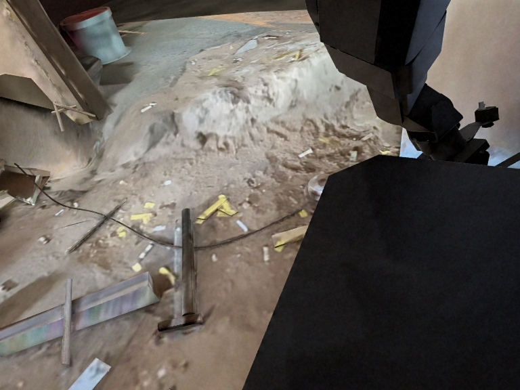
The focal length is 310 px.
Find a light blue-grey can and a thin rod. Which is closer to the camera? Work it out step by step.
Light blue-grey can: at (92, 28), depth ≈ 119.4 cm
Thin rod: at (65, 355), depth ≈ 57.3 cm
Comparison: 57.3 < 119.4
Answer: thin rod
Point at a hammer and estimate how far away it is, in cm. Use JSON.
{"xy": [187, 286], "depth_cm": 62.5}
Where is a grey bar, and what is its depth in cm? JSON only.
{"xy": [135, 292], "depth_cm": 60.0}
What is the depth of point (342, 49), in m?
0.30
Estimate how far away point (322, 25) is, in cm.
29.8
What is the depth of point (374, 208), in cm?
41.0
